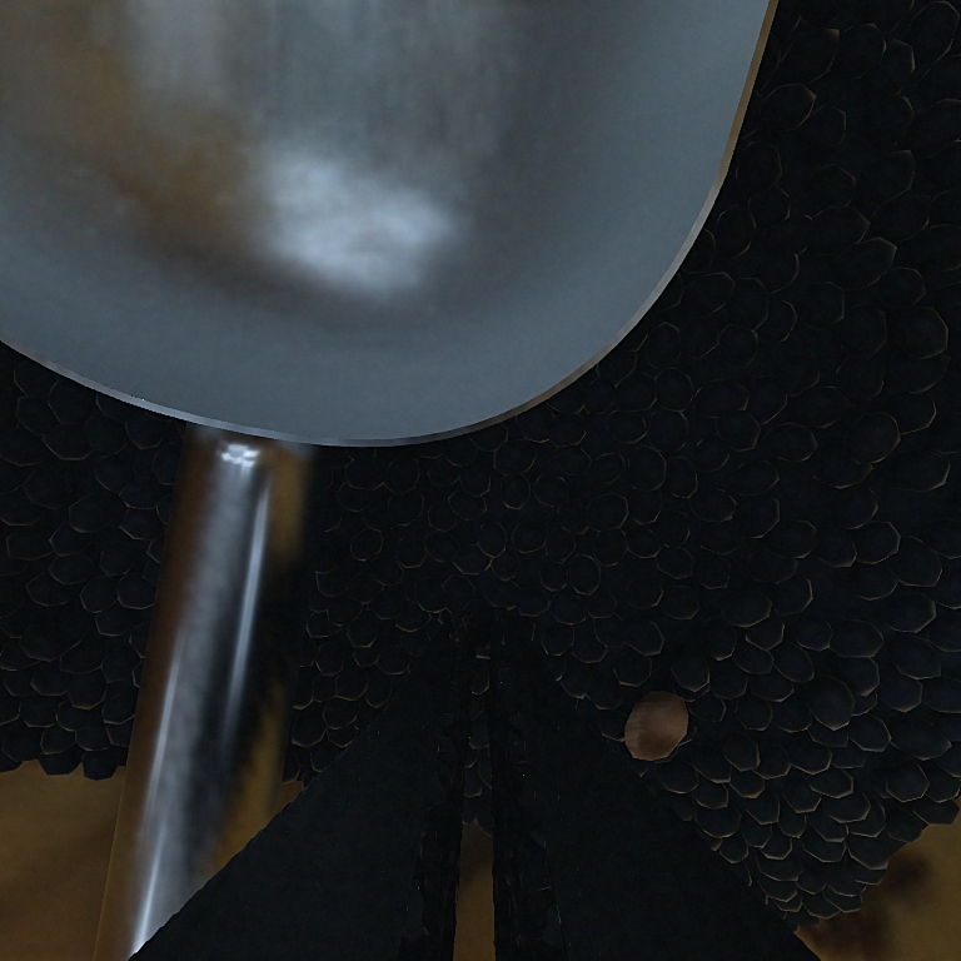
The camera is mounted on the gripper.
To be level with the black bean at pixel column 925, row 333, the gripper must still advance 0.5 in.
The side offset from the fingertips to the black bean at pixel column 925, row 333 works out to 2.9 in to the right.
To line the gripper up with the black bean at pixel column 925, row 333 in its own frame, it must move 2.2 in up.
